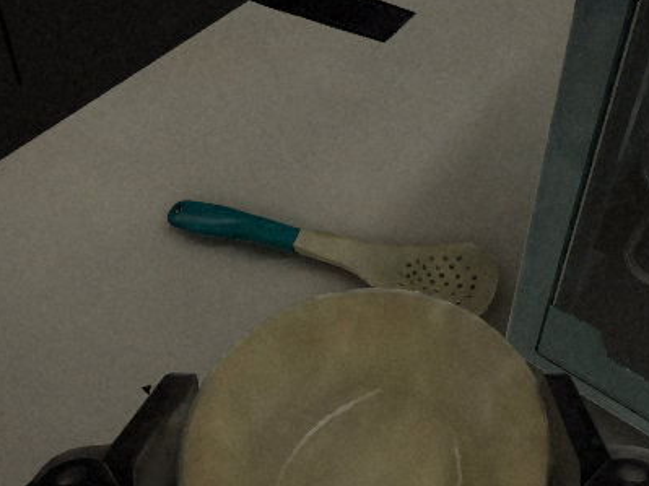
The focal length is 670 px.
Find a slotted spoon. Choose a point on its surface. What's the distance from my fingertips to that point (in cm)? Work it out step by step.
Where the fingertips would meet: at (371, 385), depth ≈ 17.0 cm
Slotted spoon: at (360, 259), depth ≈ 30.7 cm
Ahead = object depth - fingertip depth = 30.7 - 17.0 = 13.7 cm
Right of the fingertips ≈ -1.3 cm
Down from the fingertips ≈ -1.0 cm
Straight-line distance = √(ahead² + right² + down²) = √(13.7² + (-1.3)² + (-1.0)²) = 13.8 cm
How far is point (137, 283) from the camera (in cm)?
30.5
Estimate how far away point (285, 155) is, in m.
0.366
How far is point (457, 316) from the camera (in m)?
0.178
